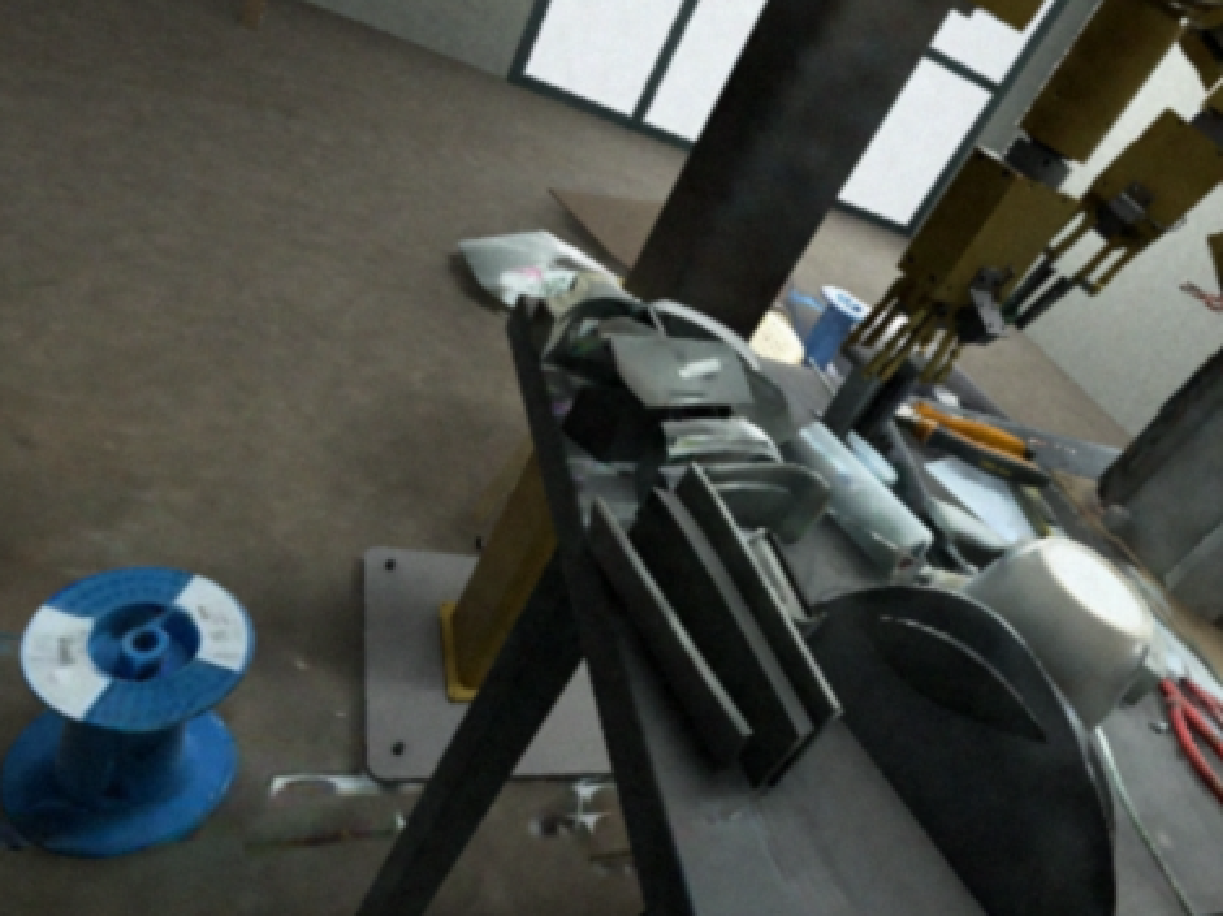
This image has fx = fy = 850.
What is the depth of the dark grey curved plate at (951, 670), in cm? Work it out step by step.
Actual size ≈ 8.9 cm
Opposite edges: (924, 831), (1077, 717)
Size in pixels = √((1077 − 924)² + (831 − 717)²) = 191 px
Depth = focal length × actual size ÷ size in pixels = 850 × 8.9 ÷ 191 = 39.6 cm
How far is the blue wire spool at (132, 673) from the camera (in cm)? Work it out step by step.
Actual size ≈ 34.6 cm
Opposite edges: (103, 858), (150, 567)
Size in pixels = √((150 − 103)² + (858 − 567)²) = 295 px
Depth = focal length × actual size ÷ size in pixels = 850 × 34.6 ÷ 295 = 99.7 cm
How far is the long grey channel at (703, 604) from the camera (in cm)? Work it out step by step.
Actual size ≈ 14.6 cm
Opposite edges: (643, 502), (796, 762)
Size in pixels = √((796 − 643)² + (762 − 502)²) = 302 px
Depth = focal length × actual size ÷ size in pixels = 850 × 14.6 ÷ 302 = 41.1 cm
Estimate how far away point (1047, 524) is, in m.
0.704
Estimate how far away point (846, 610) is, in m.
0.440
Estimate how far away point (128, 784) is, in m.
1.025
